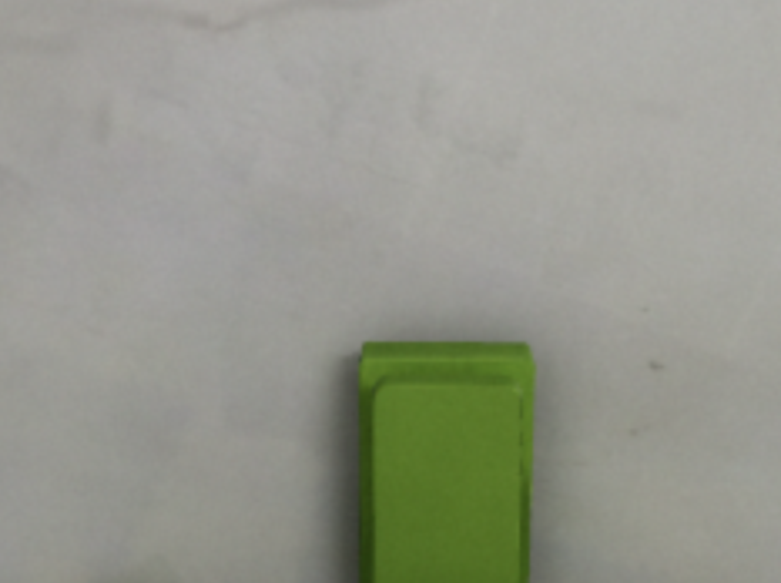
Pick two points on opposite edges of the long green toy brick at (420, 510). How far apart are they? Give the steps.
Actual size: about 3.2 cm
Edges: (358, 510), (529, 510)
Apparent size = 529 - 358 = 171 px
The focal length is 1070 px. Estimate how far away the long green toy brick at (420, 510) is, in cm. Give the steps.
Depth = focal length * actual size / apparent size = 1070 * 3.2 / 171 = 20.0 cm
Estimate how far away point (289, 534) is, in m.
0.209
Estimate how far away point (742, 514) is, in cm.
20.8
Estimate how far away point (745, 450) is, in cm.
20.6
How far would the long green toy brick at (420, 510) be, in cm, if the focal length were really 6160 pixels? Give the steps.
Depth = focal length * actual size / apparent size = 6160 * 3.2 / 171 = 115.3 cm
